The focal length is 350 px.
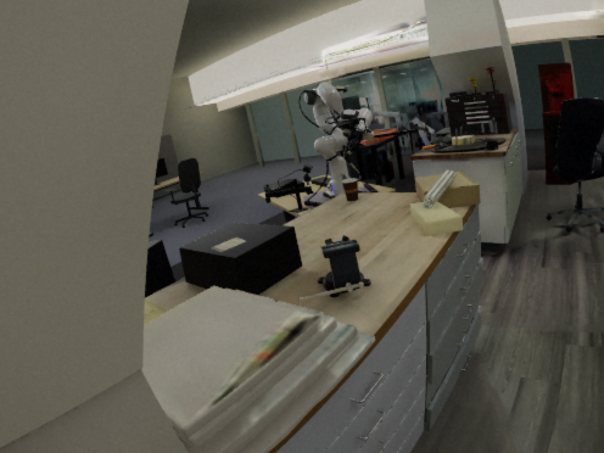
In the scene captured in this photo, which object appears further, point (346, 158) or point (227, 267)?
point (346, 158)

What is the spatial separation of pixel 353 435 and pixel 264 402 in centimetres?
36.4

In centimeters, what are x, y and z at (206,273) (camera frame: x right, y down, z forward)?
(-30.6, 15.2, 109.2)

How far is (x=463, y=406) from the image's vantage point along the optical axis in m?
1.392

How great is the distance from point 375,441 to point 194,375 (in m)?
0.644

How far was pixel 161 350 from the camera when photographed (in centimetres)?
57.5

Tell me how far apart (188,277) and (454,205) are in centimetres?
111.5

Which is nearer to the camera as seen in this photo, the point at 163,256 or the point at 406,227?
the point at 406,227

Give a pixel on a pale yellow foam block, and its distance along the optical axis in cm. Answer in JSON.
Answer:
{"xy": [447, 218], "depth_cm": 117.7}

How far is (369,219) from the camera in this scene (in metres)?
1.505

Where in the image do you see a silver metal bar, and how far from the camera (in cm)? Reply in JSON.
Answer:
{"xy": [434, 197], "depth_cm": 131.3}

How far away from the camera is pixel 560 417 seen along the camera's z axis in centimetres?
111.1

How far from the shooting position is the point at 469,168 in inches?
100.72

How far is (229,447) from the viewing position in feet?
1.473

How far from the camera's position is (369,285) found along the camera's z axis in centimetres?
96.4

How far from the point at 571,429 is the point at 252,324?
1504mm

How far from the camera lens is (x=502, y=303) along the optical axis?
6.702ft

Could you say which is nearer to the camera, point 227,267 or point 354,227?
point 227,267

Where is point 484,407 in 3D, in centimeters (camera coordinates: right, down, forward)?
(85.9, 84.2, 134.2)

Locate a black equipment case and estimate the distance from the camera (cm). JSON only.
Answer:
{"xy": [256, 250], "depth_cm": 101.1}

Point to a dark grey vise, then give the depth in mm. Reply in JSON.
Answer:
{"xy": [347, 275], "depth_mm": 877}
